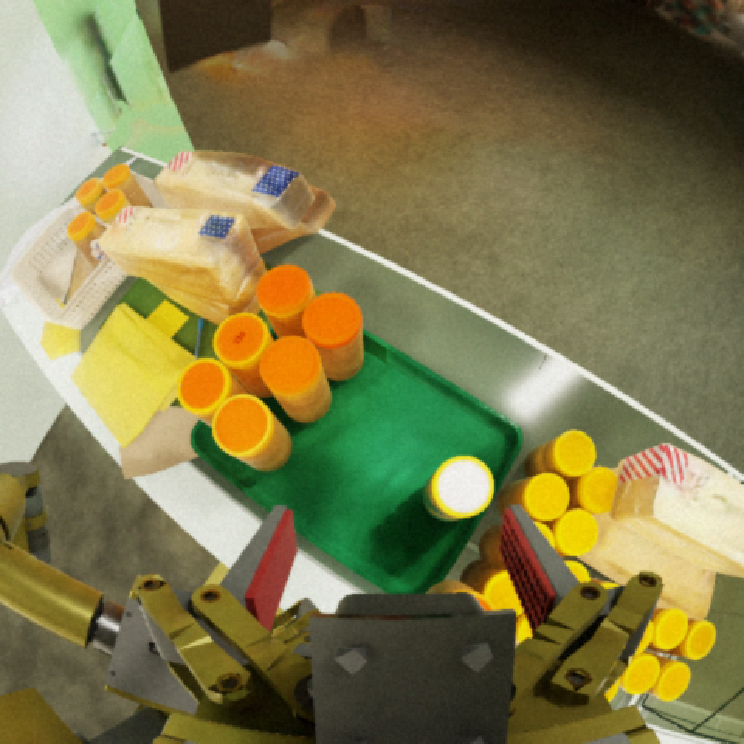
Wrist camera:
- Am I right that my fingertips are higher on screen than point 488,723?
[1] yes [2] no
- 1
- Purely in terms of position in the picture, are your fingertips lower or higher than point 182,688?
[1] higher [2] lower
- 1
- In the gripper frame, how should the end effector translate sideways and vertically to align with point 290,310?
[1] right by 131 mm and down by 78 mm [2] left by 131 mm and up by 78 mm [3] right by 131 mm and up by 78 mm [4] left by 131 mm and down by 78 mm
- 2
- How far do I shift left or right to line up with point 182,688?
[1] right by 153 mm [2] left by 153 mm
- 2
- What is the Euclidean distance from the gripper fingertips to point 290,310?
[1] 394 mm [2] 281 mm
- 1
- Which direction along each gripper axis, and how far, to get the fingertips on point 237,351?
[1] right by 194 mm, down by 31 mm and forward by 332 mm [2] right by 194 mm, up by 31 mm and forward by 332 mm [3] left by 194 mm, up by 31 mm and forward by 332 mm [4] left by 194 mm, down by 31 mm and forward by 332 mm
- 3
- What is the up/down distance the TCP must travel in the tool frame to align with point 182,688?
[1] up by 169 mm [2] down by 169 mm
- 2
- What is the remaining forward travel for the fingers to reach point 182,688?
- 8 mm
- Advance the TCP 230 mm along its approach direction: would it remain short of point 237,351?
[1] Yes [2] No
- 1
